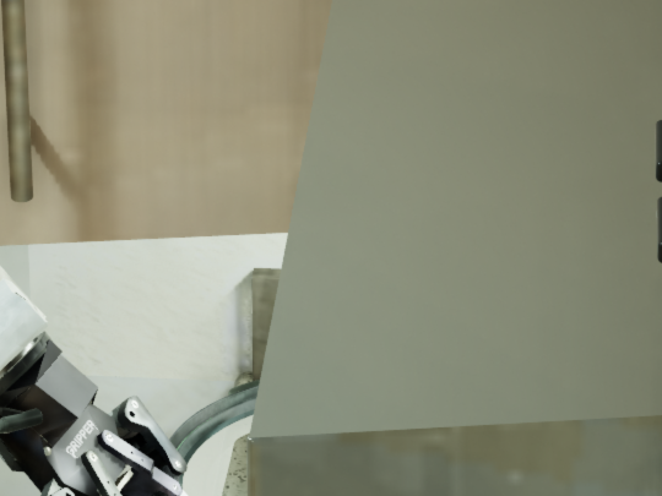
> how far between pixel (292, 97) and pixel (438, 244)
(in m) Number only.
0.61
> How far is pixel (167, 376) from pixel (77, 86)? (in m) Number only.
1.14
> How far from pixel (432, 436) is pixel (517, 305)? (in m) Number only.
0.07
